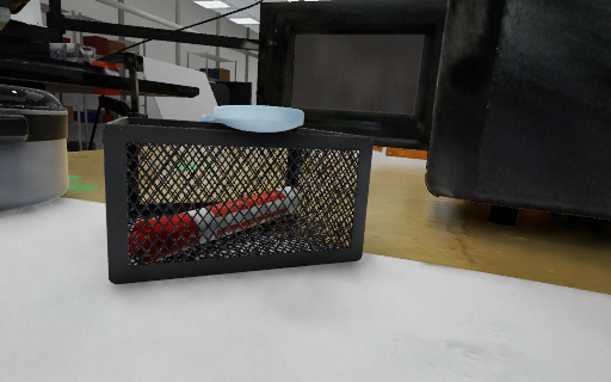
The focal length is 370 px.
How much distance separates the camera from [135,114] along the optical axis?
655mm

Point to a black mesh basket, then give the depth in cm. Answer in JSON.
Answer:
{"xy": [125, 139], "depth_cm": 13.1}

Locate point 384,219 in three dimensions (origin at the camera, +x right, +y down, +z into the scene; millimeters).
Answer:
(57, 20, 267)

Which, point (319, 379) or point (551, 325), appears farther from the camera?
point (551, 325)

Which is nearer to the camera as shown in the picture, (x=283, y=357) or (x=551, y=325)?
(x=283, y=357)

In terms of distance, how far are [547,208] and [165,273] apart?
8.74 inches

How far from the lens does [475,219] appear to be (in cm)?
28.5

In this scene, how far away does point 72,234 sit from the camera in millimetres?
189

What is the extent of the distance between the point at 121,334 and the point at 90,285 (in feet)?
0.13

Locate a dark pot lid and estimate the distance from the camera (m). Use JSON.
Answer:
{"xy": [41, 100], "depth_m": 0.229}

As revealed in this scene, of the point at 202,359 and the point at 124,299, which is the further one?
the point at 124,299

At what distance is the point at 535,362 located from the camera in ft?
0.36

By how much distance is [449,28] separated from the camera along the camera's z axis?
0.752 ft

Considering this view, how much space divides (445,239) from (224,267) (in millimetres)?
143

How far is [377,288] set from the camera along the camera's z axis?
0.502ft

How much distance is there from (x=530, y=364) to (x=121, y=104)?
0.72 m

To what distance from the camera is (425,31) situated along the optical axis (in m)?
0.67

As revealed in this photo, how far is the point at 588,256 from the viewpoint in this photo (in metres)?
0.22

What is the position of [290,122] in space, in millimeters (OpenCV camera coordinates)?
(-5, -24, 130)
